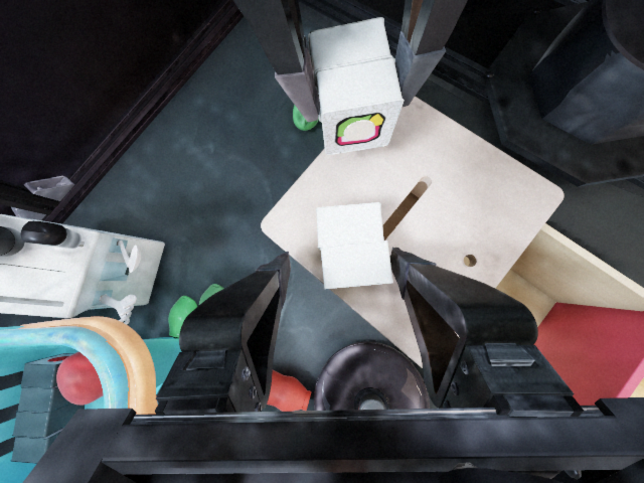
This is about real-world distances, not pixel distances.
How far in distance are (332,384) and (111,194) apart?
36.0 centimetres

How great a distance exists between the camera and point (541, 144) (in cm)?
24.7

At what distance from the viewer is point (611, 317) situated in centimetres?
17.9

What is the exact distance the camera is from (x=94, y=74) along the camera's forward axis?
27.0 cm

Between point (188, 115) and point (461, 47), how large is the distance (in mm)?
363

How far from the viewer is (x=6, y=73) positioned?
8.74 inches

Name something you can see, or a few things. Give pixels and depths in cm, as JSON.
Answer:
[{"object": "white block", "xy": [336, 269], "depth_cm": 12.6}]

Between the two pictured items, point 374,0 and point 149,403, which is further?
point 374,0

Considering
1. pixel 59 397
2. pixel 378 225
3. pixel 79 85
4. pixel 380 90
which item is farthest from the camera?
pixel 79 85

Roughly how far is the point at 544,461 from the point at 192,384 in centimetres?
8.7

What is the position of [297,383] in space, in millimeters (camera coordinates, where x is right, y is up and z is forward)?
(-25, -142, 239)

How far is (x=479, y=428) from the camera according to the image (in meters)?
0.056

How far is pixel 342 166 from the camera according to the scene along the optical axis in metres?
0.174

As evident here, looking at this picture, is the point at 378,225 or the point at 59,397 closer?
the point at 378,225

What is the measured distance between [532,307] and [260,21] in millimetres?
305

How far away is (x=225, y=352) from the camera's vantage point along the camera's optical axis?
0.078m

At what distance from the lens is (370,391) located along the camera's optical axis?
0.234 metres

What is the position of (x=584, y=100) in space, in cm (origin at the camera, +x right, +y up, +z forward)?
(23.6, 12.7, 21.6)
